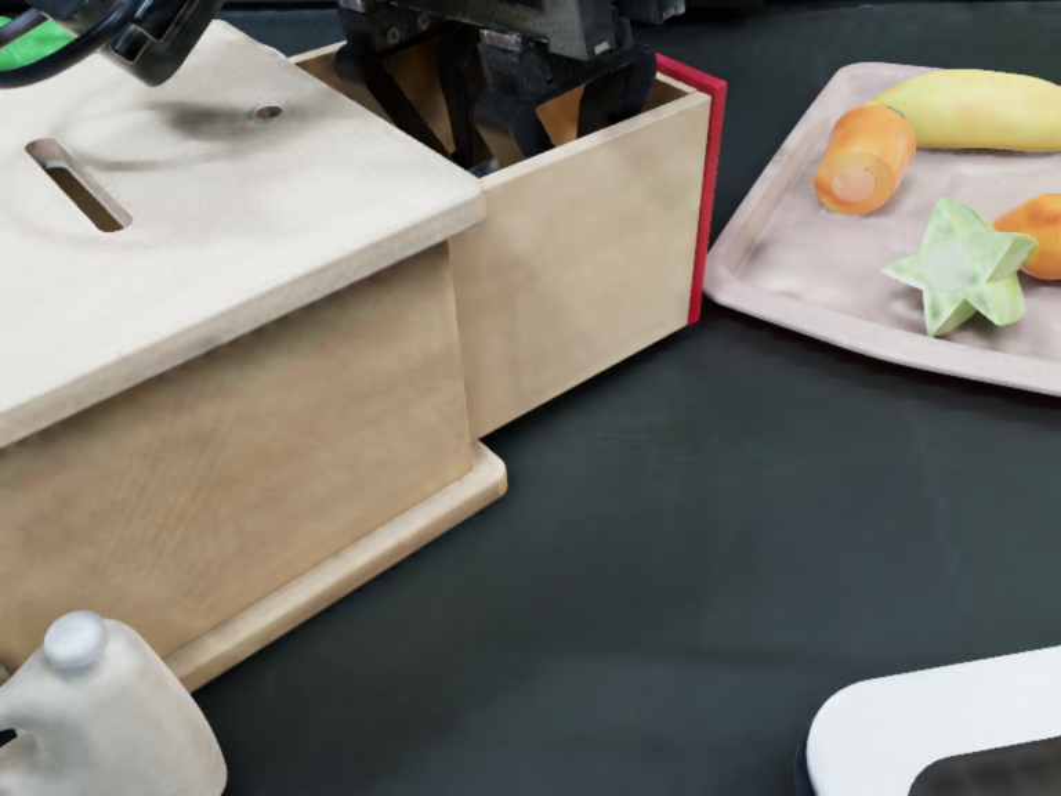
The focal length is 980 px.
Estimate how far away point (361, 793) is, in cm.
23.9
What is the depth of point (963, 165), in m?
0.432
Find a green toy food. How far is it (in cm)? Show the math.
Position in the image: (952, 241)
Edge pixels: (922, 239), (1019, 318)
Size in pixels = √((1019 − 922)² + (318 − 239)²) = 125 px
True size ≈ 4.1 cm
Depth = focal length × true size / size in pixels = 980 × 4.1 / 125 = 32.1 cm
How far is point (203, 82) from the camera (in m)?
0.284
